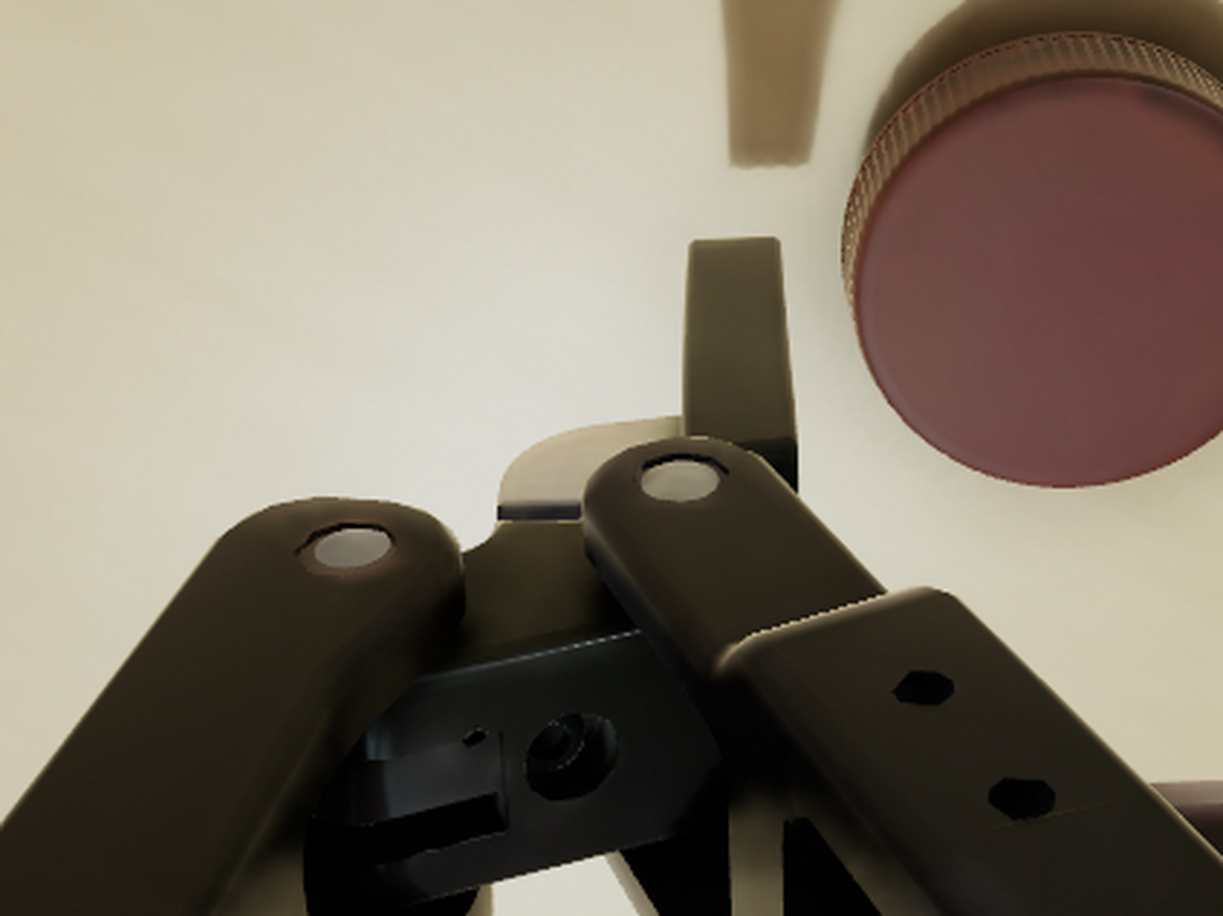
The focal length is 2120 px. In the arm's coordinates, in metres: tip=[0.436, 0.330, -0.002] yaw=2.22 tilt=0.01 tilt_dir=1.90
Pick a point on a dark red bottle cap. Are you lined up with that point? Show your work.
Dark red bottle cap: at (1140, 261)
Going straight down, the gripper lands at: (1111, 270)
Error right in the image ≈ 0.002 m
Error up in the image ≈ 0.001 m
Image right, in the arm's axes = (cos(yaw), sin(yaw)) = (cos(2.22), sin(2.22)) = (-0.605, 0.797)
Image up, in the arm's axes = (-sin(yaw), cos(yaw)) = (-0.797, -0.605)
Move = error right × image right + error up × image up = 0.002 × (-0.605, 0.797) + 0.001 × (-0.797, -0.605) = (-0.002, 0.001) m
Target = tip + move = (0.436, 0.330) + (-0.002, 0.001) = (0.434, 0.331) m
Distance to move = √((-0.002)² + 0.001²) = 0.002 m
Lined up (within 0.02 m)? 0.002 < 0.02, so yes
